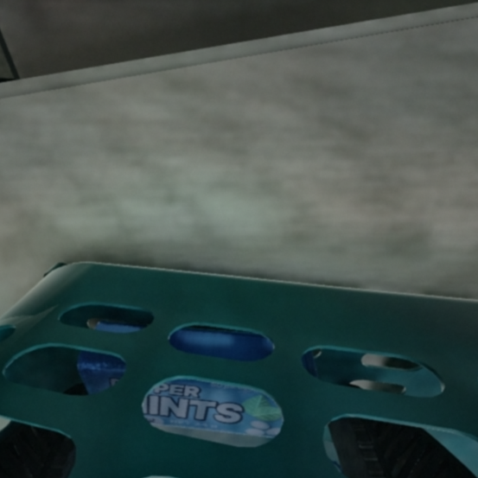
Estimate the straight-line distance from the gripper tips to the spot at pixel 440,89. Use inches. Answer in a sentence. The distance from the fingertips to the spot at pixel 440,89 is 4.8 in.
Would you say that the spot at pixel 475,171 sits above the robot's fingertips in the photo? Yes.
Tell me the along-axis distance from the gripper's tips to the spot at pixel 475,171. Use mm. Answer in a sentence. The approach-axis offset between the TCP and the spot at pixel 475,171 is 12 mm.
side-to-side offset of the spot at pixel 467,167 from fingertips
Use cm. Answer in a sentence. With respect to the gripper tips, the lateral displacement of the spot at pixel 467,167 is 6.8 cm to the right.
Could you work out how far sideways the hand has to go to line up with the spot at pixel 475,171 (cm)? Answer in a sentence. The left-right offset of the spot at pixel 475,171 with respect to the end effector is 7.0 cm to the right.
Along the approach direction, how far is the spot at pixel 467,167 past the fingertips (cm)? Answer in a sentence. The fingertips would draw level with the spot at pixel 467,167 after a forward move of 1.3 cm.
